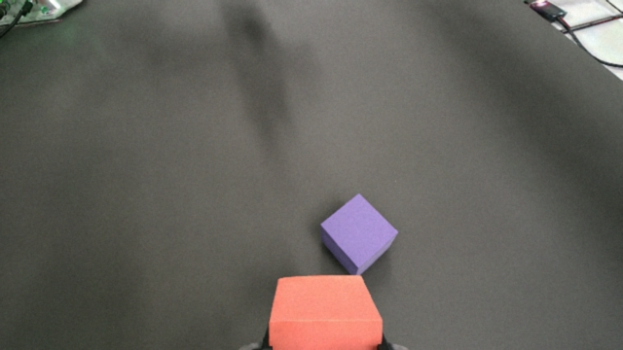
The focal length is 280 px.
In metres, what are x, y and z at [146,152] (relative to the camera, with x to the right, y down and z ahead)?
(-0.270, -0.037, 0.456)

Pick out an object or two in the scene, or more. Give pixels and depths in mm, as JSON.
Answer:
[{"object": "purple block", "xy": [366, 240], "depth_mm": 303}]

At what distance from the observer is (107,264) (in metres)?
0.366

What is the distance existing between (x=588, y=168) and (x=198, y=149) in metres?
0.579

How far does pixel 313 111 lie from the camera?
478 millimetres

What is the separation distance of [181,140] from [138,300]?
0.244 meters

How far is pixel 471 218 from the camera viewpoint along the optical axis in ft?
1.208

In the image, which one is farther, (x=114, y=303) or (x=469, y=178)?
(x=469, y=178)

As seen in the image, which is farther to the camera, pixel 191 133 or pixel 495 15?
pixel 495 15

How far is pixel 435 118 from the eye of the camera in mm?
455

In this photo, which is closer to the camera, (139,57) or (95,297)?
(95,297)

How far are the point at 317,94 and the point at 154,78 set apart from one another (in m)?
0.326

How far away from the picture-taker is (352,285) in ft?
0.613

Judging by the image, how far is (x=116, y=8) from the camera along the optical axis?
2.240 ft

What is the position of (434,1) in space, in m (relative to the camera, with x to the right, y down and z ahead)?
(0.272, -0.384, 0.617)

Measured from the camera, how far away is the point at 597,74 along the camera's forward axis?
0.477 m

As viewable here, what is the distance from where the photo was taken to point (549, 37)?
0.531 meters

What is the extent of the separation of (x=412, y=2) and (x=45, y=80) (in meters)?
0.787
